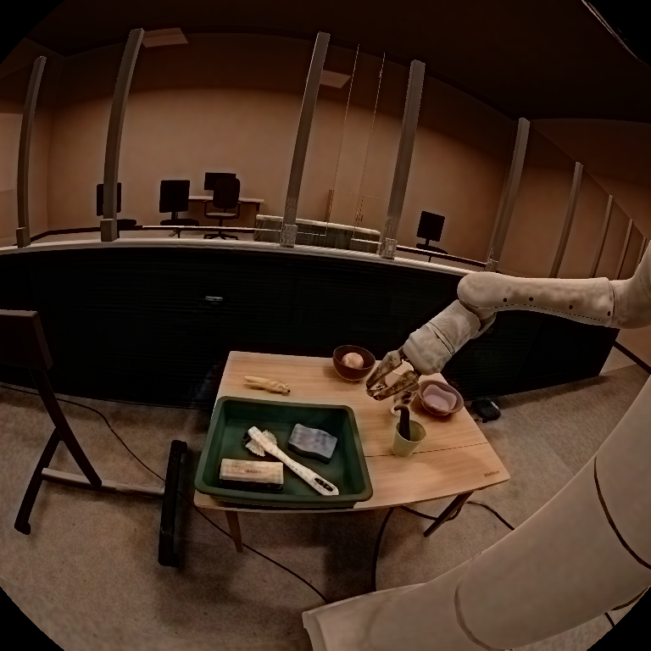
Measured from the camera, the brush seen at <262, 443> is 60.1 centimeters away.
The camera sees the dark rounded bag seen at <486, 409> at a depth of 150.0 centimeters.
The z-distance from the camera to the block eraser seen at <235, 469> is 52.3 centimeters.
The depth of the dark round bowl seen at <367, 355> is 97.8 centimeters.
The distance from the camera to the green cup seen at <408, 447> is 62.8 centimeters.
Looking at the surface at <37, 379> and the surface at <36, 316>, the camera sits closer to the surface at <36, 316>.
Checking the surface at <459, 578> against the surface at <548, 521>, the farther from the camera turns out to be the surface at <459, 578>.
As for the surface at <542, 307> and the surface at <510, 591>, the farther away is the surface at <542, 307>.
